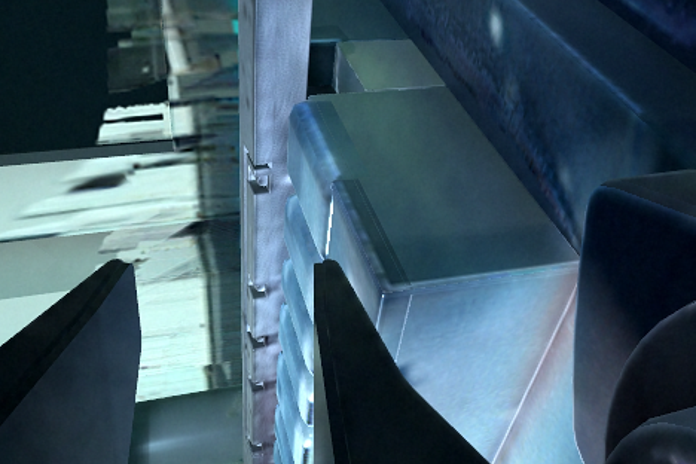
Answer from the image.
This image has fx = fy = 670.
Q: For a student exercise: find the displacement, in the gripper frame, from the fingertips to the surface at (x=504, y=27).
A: Travel 4.4 centimeters to the right, 3.1 centimeters up and 4.7 centimeters forward.
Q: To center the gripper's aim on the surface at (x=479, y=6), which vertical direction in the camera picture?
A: Up, in the camera frame.
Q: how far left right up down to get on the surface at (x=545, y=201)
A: 4.9 centimeters to the right and 0.4 centimeters up to line up with the surface at (x=545, y=201).
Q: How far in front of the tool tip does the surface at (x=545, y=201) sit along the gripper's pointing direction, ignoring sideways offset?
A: Roughly 3.1 centimeters ahead of the tips.
